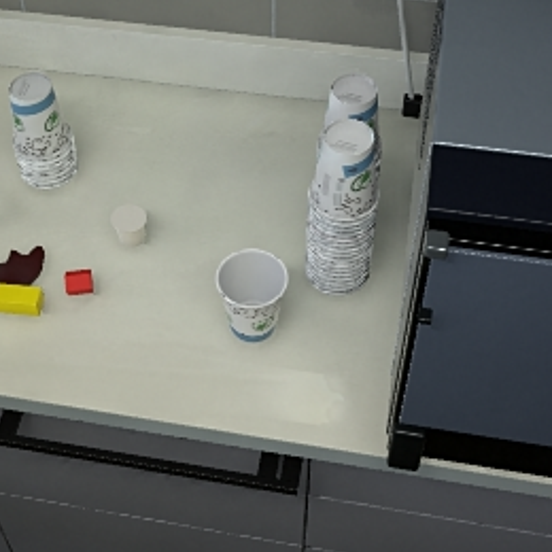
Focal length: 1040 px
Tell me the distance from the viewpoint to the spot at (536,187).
approximately 0.96 metres
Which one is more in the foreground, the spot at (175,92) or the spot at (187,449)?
the spot at (187,449)
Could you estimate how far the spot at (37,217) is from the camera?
approximately 1.50 metres
